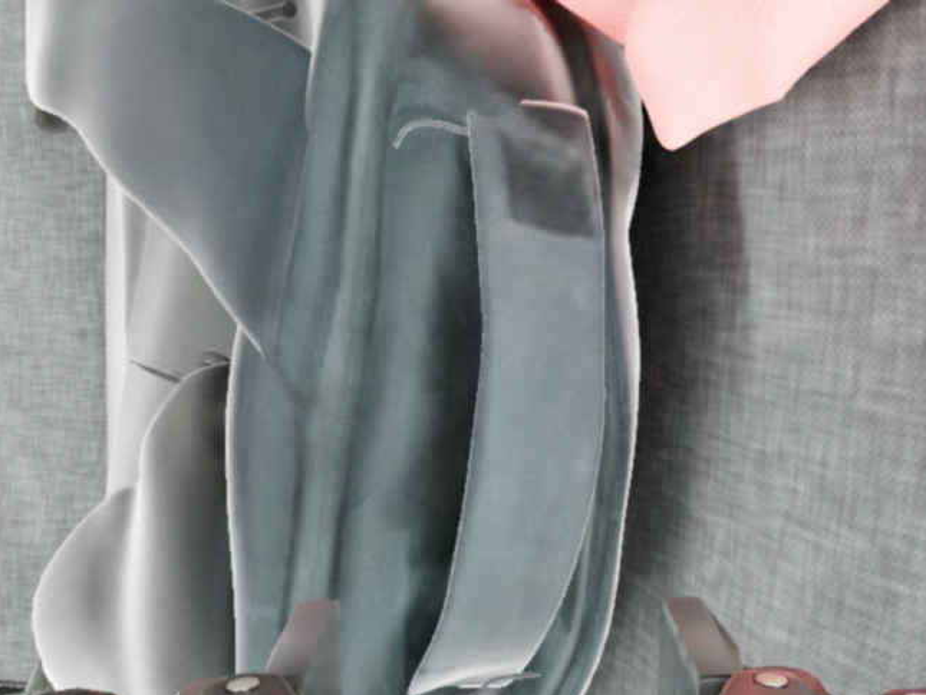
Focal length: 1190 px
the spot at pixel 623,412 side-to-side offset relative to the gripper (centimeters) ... right 3
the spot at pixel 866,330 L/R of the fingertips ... right
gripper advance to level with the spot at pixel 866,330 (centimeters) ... 9
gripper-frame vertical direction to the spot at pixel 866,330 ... up
